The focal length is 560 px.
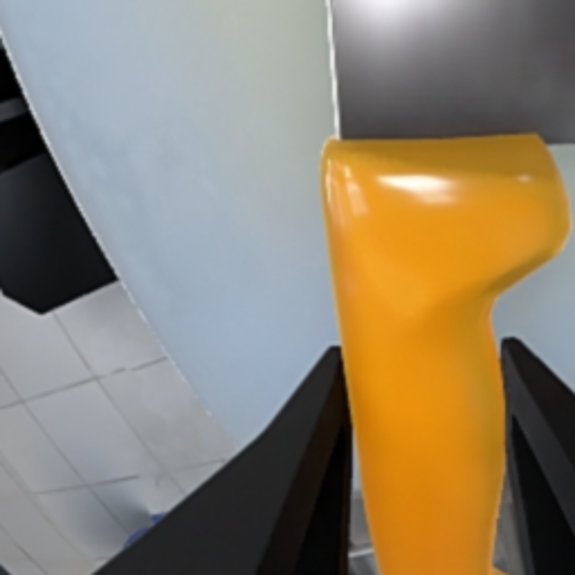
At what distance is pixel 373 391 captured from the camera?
97 mm

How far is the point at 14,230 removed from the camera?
0.890 metres

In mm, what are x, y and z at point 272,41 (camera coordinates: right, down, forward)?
(-4, -43, 93)

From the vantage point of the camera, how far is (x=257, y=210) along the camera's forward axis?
108 mm

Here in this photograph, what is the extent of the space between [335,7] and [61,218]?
34.18 inches

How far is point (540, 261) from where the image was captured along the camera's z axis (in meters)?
0.082

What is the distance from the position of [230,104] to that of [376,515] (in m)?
0.087

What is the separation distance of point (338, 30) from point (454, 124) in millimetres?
24

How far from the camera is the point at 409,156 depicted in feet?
0.267

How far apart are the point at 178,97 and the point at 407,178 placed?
0.157 feet

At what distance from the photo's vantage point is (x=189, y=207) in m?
0.111

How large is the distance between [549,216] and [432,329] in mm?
26

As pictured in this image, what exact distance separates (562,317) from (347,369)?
4.7cm

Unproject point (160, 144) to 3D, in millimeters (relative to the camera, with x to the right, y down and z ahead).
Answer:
(-26, -27, 106)

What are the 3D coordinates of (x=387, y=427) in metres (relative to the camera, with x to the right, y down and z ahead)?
(0.017, 0.026, 0.099)

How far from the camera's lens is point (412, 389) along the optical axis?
94 millimetres

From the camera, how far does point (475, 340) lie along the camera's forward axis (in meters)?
0.089

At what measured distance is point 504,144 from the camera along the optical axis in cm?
7.9
